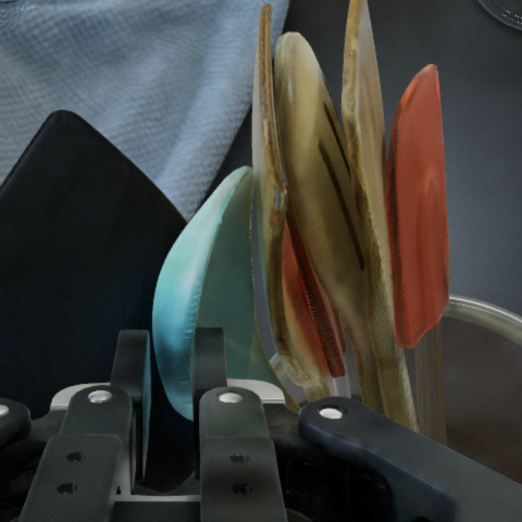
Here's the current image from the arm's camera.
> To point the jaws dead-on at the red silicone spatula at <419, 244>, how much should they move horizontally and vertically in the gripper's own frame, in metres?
0.078 to the right and 0.013 up
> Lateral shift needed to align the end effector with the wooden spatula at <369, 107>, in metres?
0.052 to the right
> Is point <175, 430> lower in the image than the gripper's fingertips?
yes
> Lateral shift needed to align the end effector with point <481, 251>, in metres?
0.172 to the right
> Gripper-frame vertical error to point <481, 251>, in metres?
0.047 down
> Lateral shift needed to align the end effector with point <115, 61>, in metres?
0.045 to the left
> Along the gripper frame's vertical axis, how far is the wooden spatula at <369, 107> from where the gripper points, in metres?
0.060 up
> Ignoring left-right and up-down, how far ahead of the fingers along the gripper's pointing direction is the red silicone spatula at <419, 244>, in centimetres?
7.2
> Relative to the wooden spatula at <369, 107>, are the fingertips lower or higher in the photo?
lower
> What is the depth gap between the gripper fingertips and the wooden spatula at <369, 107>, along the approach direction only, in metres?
0.036
